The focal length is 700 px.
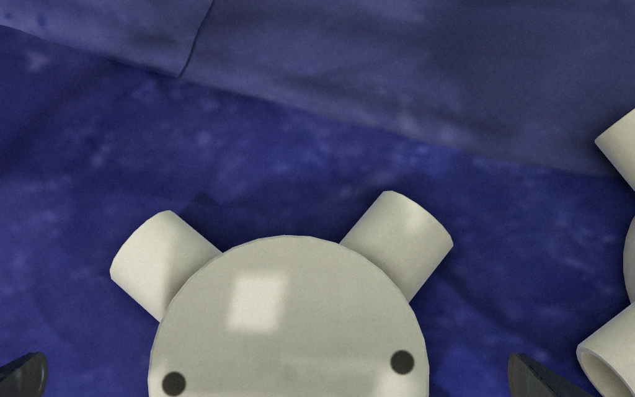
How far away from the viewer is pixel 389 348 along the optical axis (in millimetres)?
165

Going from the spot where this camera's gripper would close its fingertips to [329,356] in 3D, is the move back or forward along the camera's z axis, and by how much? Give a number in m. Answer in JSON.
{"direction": "forward", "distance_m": 0.026}

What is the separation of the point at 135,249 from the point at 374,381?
7.0cm

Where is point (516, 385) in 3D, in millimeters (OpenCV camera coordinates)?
(36, 34, 127)

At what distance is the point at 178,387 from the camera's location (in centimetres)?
16.3

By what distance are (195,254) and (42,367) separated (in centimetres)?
5.8

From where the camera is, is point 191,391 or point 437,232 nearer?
point 191,391

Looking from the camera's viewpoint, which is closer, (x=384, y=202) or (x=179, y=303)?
(x=179, y=303)

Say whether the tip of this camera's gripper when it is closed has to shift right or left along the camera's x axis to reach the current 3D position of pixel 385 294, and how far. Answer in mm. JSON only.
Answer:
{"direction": "right", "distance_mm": 24}

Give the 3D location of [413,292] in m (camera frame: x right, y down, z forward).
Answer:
(0.025, 0.025, 0.186)

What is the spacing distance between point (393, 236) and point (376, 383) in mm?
39

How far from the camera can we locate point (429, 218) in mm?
183

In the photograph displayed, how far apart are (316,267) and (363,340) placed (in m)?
0.021

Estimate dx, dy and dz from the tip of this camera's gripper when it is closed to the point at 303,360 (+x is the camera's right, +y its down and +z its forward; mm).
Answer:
(4, 9, 25)

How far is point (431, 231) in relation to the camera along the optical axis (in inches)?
7.21

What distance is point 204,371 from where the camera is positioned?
6.46 inches

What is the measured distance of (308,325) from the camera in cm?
16.7

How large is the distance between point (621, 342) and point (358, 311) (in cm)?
6.9

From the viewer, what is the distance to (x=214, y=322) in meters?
0.167

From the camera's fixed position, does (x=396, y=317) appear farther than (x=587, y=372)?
No

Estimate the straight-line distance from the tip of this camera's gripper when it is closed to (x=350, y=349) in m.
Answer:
0.031

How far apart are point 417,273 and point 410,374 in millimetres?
30

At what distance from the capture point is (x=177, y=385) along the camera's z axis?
0.535 ft

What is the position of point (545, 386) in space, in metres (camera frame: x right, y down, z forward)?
(0.036, 0.030, 0.111)

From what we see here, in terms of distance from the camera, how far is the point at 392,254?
0.181 m
